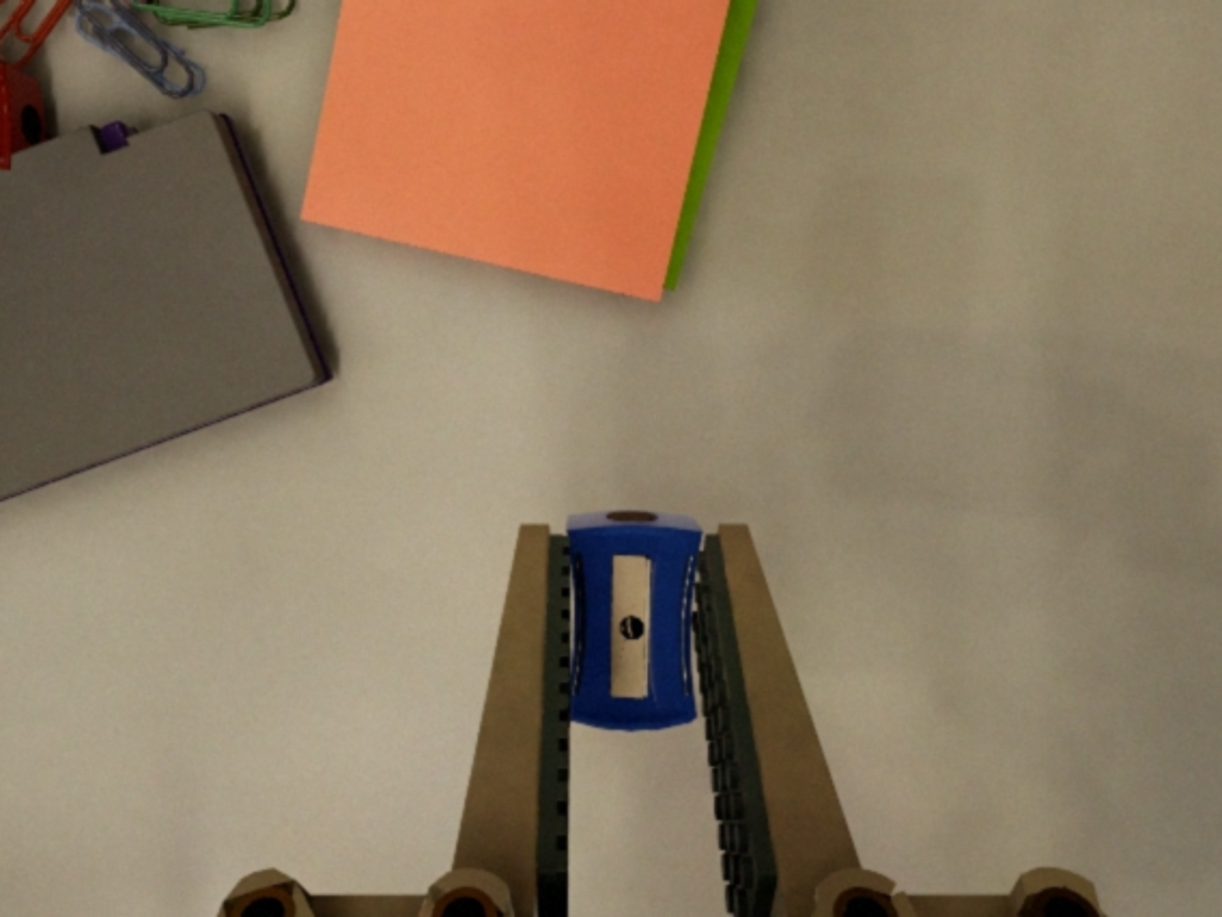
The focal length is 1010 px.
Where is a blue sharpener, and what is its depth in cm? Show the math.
Position in the image: (622, 629)
Opposite edges: (634, 510), (634, 731)
Apparent size = 731 - 510 = 221 px
Physical size ≈ 3.3 cm
Distance = focal length * physical size / apparent size = 1010 * 3.3 / 221 = 15.1 cm
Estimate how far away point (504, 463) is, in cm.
22.1
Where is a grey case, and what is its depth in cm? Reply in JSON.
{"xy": [69, 298], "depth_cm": 20.2}
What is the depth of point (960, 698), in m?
0.229
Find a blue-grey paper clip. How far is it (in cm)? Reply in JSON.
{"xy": [117, 44], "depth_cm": 20.5}
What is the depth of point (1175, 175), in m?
0.213
